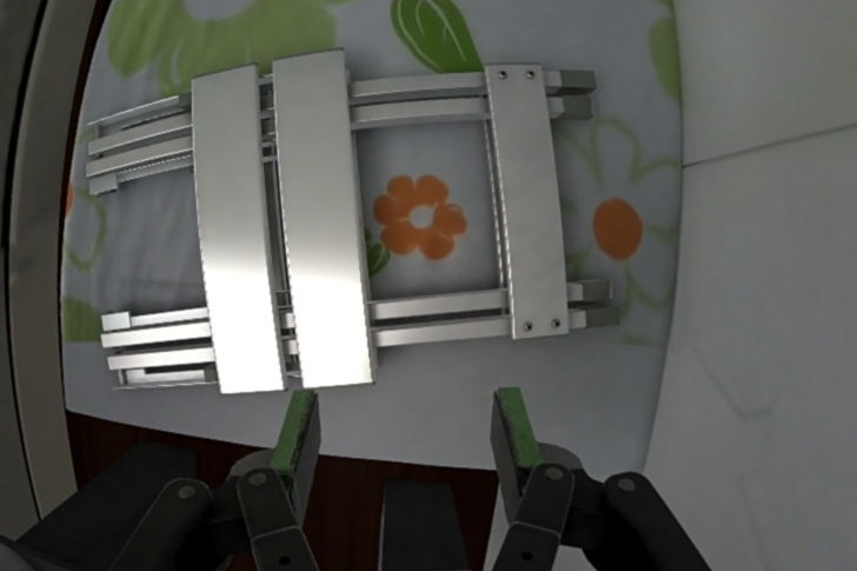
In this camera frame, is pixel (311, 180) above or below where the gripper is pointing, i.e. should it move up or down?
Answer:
up
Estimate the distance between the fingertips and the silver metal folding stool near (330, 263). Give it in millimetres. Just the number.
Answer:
192
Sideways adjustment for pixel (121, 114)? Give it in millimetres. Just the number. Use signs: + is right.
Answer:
-242
